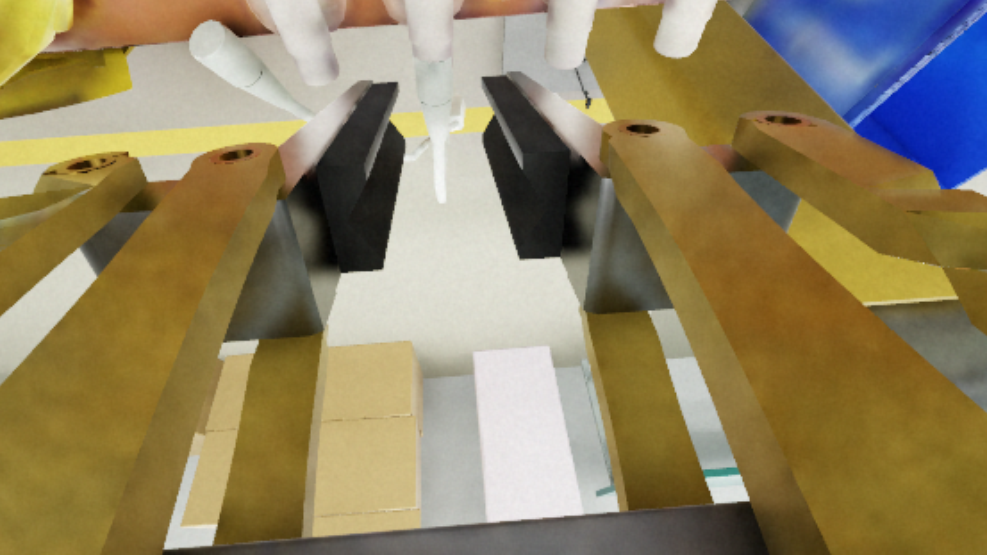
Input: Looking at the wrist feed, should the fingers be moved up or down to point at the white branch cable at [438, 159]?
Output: down
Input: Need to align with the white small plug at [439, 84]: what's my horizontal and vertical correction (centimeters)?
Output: 0.0 to the left; 0.7 up
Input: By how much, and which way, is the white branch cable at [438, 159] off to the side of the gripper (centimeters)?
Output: 0.2 to the left
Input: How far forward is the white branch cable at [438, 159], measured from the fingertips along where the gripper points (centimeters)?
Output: 2.7
